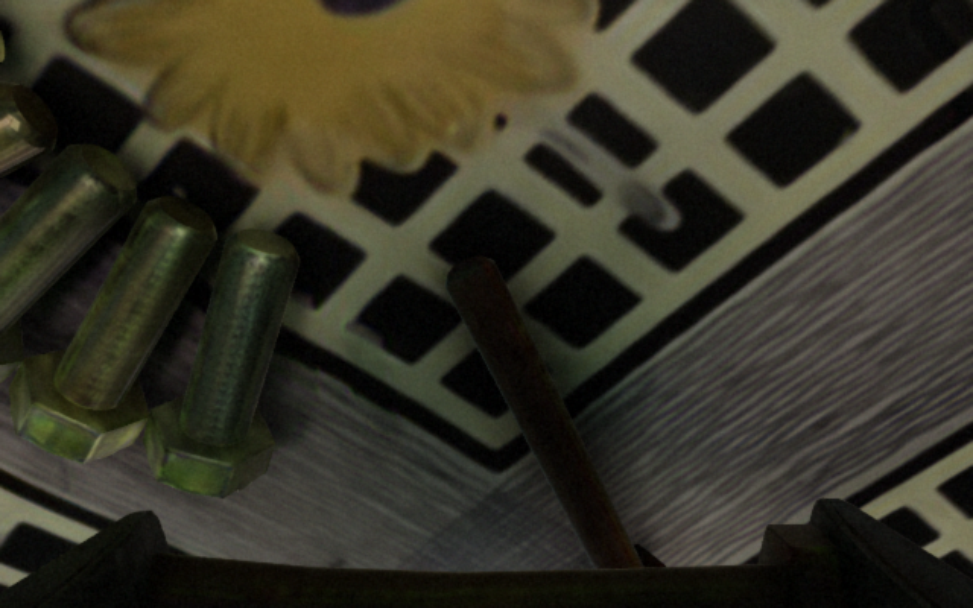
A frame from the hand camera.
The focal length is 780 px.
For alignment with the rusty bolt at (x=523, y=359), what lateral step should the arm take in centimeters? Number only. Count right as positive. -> +0.7
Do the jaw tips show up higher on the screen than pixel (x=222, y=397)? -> no
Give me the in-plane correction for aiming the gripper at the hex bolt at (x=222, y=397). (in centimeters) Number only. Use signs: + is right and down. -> [-4.2, +0.0]
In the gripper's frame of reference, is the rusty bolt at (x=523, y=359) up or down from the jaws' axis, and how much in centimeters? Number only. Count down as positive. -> -0.4
